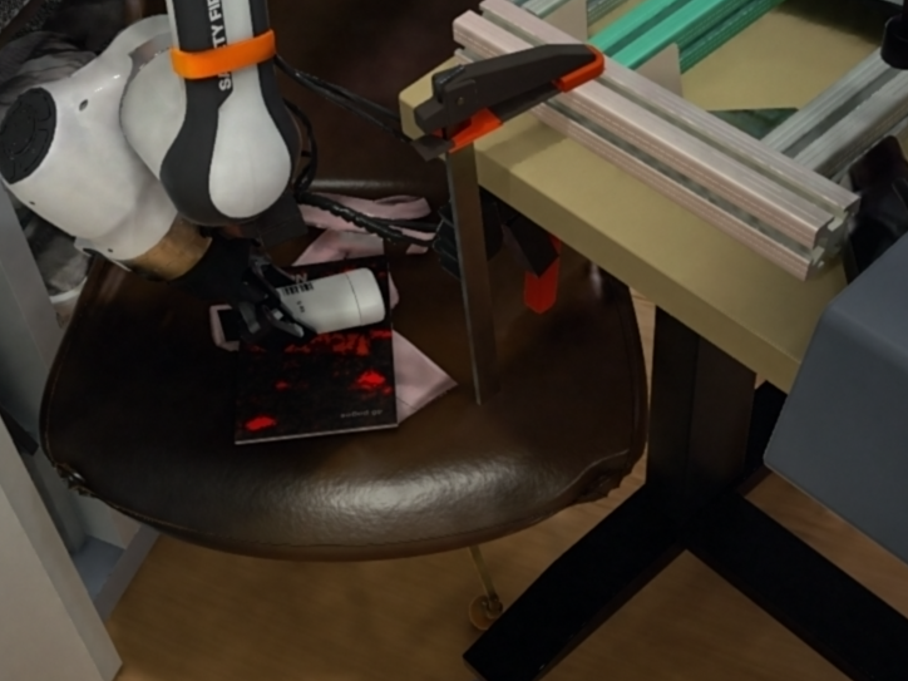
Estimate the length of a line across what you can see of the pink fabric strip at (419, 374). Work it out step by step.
True size ≈ 4.4 cm
Edges: (395, 376), (446, 373)
Size in the image = √((446 − 395)² + (376 − 373)²) = 51 px
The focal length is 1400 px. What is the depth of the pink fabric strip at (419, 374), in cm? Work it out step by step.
Distance = focal length × true size / size in the image = 1400 × 4.4 / 51 = 120.8 cm
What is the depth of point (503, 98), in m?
0.803
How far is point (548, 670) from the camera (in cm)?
142.1
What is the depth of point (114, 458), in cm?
121.4
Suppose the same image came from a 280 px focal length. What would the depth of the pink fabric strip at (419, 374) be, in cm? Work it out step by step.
Distance = focal length × true size / size in the image = 280 × 4.4 / 51 = 24.2 cm
